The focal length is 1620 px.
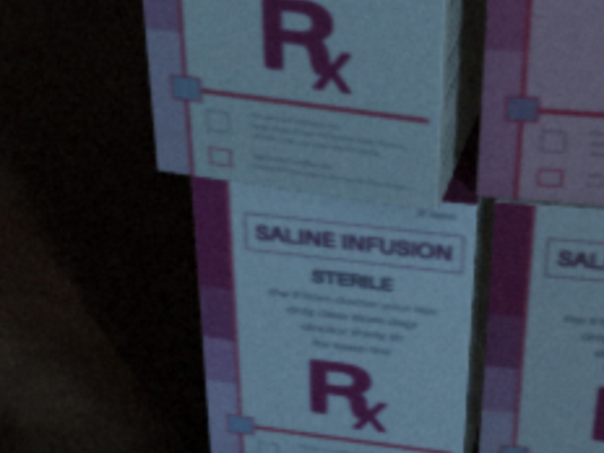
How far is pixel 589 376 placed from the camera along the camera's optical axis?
17.15 inches

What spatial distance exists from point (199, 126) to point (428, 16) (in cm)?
7.0

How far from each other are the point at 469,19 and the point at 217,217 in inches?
3.28

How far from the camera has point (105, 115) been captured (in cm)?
66.6

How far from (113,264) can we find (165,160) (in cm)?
16.6

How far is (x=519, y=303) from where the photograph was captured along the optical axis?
16.76 inches

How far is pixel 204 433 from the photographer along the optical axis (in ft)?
1.659

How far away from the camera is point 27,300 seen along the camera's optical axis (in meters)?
0.564

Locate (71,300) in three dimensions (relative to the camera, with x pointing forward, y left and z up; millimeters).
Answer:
(563, 81, -26)

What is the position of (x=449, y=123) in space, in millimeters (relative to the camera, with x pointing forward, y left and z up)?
(402, -36, 25)

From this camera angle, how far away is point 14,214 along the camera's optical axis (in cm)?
60.8

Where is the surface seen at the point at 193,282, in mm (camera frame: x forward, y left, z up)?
(571, 38, -20)

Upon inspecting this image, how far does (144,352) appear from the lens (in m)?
0.539

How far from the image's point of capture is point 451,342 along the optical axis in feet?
1.425

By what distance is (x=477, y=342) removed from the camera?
462 millimetres
